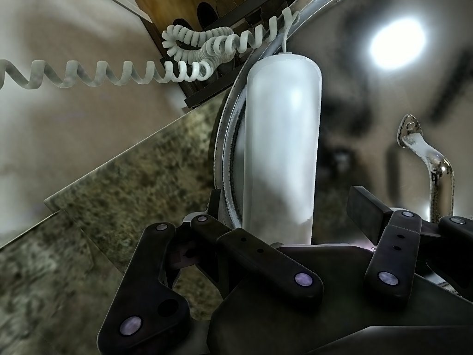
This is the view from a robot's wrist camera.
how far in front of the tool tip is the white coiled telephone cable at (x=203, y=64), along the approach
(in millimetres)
39mm
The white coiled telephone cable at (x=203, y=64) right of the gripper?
No
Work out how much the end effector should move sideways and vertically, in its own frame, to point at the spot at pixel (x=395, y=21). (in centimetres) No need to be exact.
7cm right, 11cm up
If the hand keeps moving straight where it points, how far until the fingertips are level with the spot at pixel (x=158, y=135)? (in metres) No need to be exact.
0.05m
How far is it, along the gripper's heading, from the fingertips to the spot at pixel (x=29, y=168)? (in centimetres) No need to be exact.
8cm
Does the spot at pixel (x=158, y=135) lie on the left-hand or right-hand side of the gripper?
Left
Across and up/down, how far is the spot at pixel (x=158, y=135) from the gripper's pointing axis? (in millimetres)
104mm left, 33mm up
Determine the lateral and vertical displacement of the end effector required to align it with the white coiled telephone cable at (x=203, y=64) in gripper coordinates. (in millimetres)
59mm left, 90mm up
